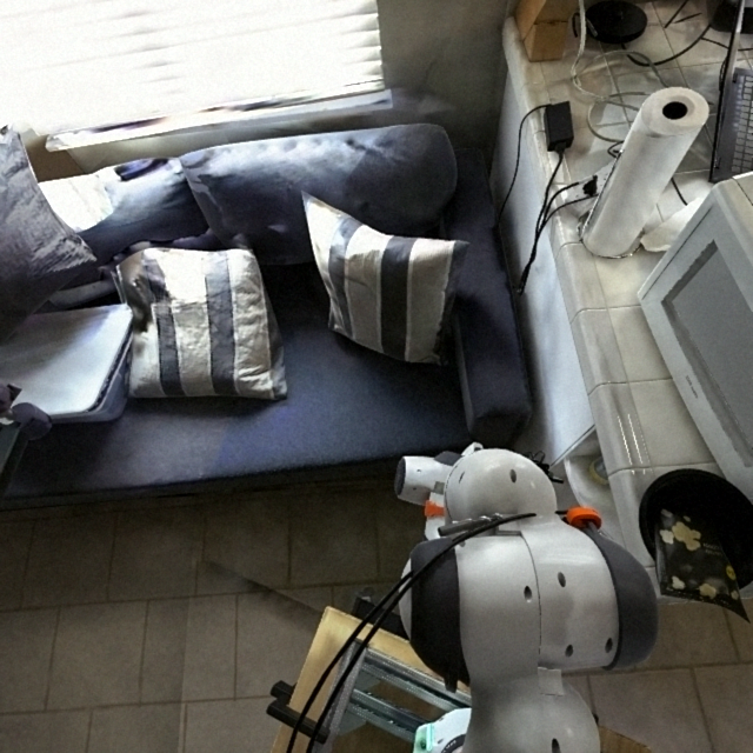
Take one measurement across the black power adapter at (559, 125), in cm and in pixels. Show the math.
Actual span ≈ 6.0 cm
Endpoints: (544, 127), (572, 124)
Span in pixels = sqrt((572 - 544)^2 + (127 - 124)^2) = 28 px
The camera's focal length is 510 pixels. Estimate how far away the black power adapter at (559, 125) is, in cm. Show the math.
Distance from the camera = focal length * actual span / span in pixels = 510 * 6.0 / 28 = 109.3 cm
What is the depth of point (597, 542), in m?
0.450
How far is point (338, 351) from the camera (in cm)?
153.8
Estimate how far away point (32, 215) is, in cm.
117.3
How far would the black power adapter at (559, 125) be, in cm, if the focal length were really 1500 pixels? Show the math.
Distance from the camera = focal length * actual span / span in pixels = 1500 * 6.0 / 28 = 321.4 cm
